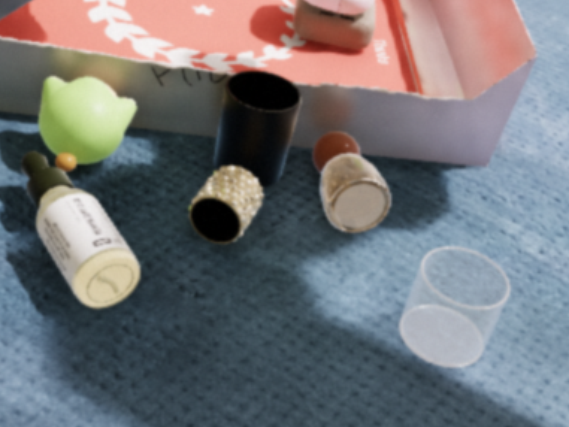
Distance of the speckled glass container at (357,188) from the lens? Round it. 46 cm
What's the z-distance of the black cup at (269,99) from the camera? Round it. 49 cm
I'm checking: the small glass bottle at (76,236) further than 90 cm from the camera? no
how far the green toy at (96,126) from the small glass bottle at (76,236)
Round it. 7 cm
Distance, the black cup at (269,99) to the clear container at (436,311)? Round it. 15 cm
How much farther from the viewer is the spot at pixel (120,32) than the green toy at (96,126)? Round it. 12 cm
how far is the speckled glass container at (357,188) from the studded cylinder at (208,217) in real life
Round it. 7 cm
